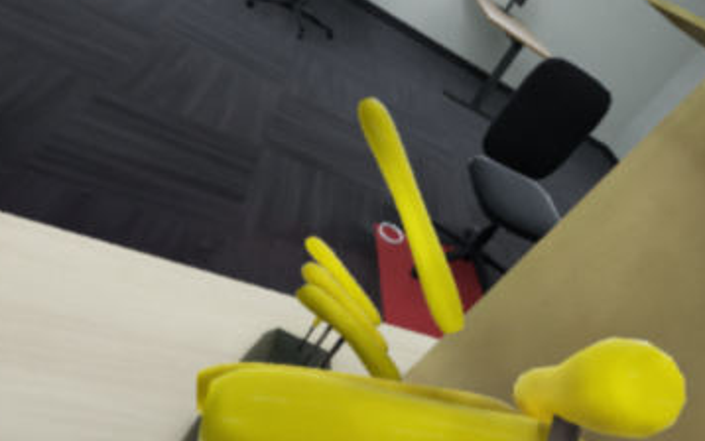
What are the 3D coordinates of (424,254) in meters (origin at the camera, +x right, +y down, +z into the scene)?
(0.027, 0.012, 0.151)

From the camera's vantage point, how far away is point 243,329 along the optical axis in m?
0.364

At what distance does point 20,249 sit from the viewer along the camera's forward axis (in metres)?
0.344

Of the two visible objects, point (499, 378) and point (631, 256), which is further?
point (499, 378)

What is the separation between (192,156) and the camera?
1.832 m

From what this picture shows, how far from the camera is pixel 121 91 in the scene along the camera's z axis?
1931 mm

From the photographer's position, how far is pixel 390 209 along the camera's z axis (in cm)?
217.0

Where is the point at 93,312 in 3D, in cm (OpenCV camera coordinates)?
(-16.8, 6.3, 33.1)

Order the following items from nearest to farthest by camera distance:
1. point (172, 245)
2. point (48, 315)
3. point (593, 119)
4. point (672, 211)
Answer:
point (672, 211) → point (48, 315) → point (172, 245) → point (593, 119)

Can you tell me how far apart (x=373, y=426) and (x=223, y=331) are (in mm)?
268

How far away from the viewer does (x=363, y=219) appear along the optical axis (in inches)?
79.33

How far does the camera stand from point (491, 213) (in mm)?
1590

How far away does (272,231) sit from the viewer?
1721 mm

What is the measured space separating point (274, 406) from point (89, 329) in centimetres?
26.2

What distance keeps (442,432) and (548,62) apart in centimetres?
179.7

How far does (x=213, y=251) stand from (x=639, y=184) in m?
1.457

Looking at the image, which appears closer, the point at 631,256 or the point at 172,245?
the point at 631,256

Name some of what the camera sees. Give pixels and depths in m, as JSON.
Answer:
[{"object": "yellow rod", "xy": [343, 424], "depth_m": 0.108}, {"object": "yellow-handled utensil", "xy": [648, 388], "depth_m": 0.073}]
